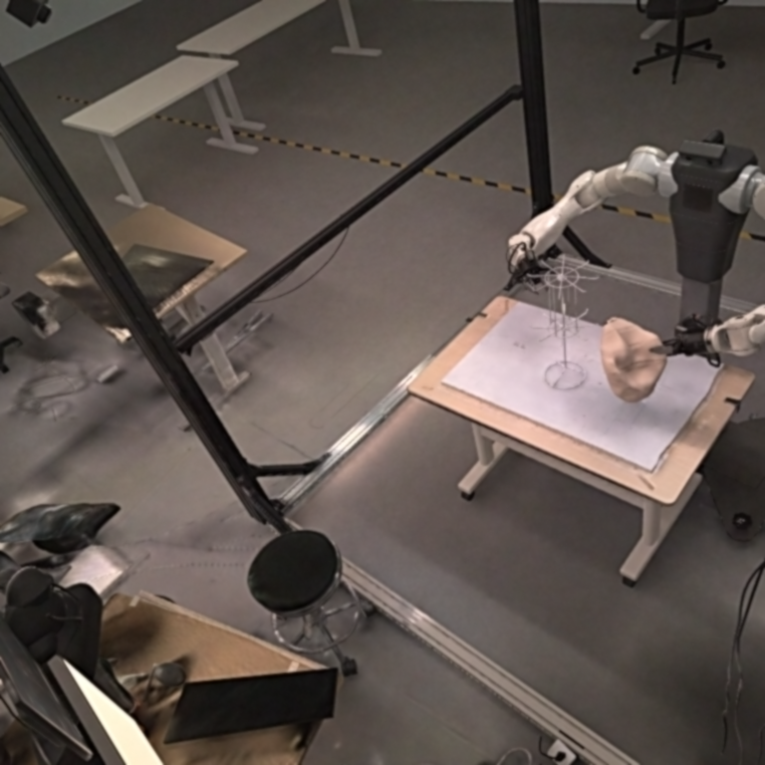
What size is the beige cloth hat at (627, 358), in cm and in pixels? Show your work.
True size ≈ 20.5 cm
Edges: (612, 390), (642, 329)
Size in pixels = sqrt((642 - 612)^2 + (390 - 329)^2) = 68 px
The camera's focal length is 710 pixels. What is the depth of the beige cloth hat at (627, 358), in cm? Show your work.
Depth = focal length * true size / size in pixels = 710 * 20.5 / 68 = 214.0 cm
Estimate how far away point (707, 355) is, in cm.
209.2
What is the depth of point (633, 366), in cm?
215.4
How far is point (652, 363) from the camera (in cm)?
214.6
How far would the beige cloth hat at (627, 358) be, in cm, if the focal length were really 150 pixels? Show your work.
Depth = focal length * true size / size in pixels = 150 * 20.5 / 68 = 45.2 cm
